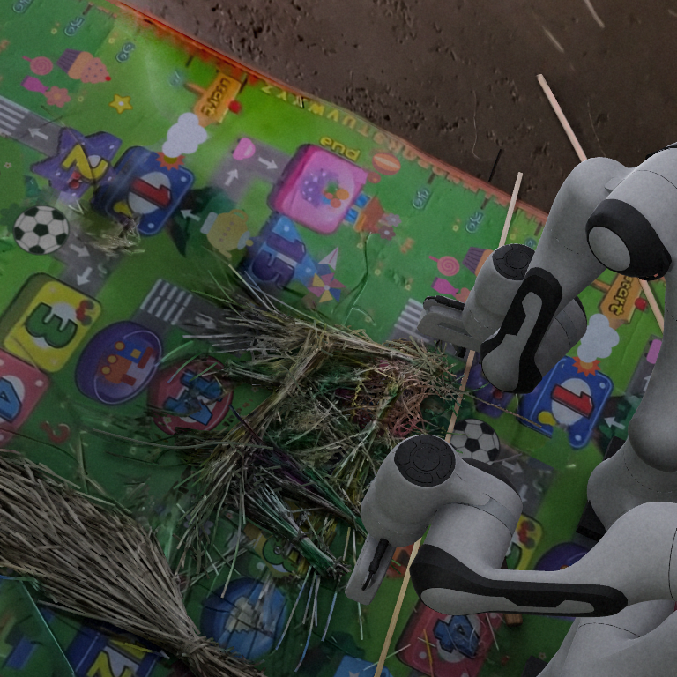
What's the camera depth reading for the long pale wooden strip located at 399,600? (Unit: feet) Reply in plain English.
The long pale wooden strip located at 399,600 sits 9.2 feet from the camera.
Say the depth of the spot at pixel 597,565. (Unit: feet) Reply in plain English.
The depth of the spot at pixel 597,565 is 7.0 feet.
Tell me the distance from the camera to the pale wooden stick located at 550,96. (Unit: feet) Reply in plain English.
The camera is separated from the pale wooden stick located at 550,96 by 10.8 feet.
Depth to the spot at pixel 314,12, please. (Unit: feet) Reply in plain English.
The spot at pixel 314,12 lies at roughly 10.9 feet from the camera.
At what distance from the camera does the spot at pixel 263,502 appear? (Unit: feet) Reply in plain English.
The camera sees the spot at pixel 263,502 at a depth of 9.3 feet.
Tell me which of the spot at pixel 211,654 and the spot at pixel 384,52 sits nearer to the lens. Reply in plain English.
Of the spot at pixel 211,654 and the spot at pixel 384,52, the one in front from the camera's view is the spot at pixel 211,654.
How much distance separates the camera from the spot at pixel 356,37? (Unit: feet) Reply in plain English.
The camera is separated from the spot at pixel 356,37 by 10.8 feet.
